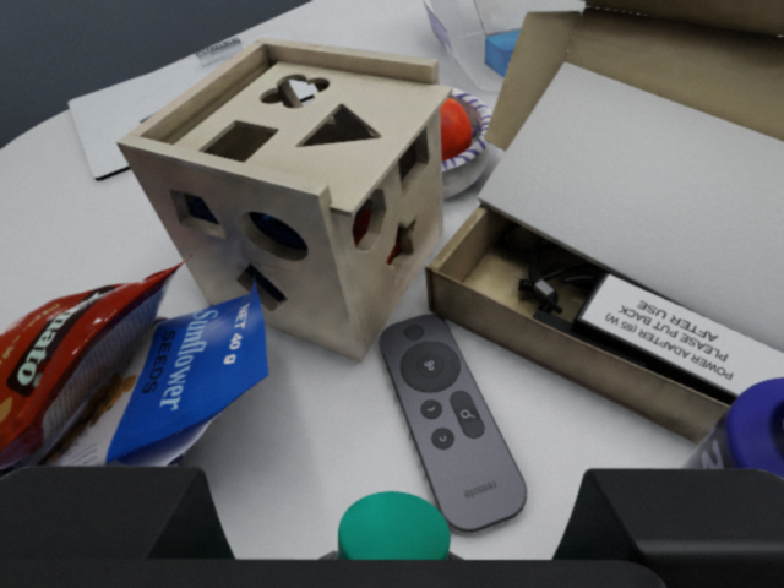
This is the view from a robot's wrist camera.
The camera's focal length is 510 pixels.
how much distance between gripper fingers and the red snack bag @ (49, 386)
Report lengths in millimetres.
177 millimetres.
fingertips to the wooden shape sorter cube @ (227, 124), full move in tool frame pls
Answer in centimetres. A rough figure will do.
10 centimetres left, 11 centimetres up, 22 centimetres forward.
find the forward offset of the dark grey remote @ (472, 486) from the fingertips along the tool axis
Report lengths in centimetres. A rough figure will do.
11 centimetres.
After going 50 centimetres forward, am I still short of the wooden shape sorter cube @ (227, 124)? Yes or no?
No.
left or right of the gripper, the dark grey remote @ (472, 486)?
Right.
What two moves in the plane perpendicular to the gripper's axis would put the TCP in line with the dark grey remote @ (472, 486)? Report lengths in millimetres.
45 millimetres right, 73 millimetres down.
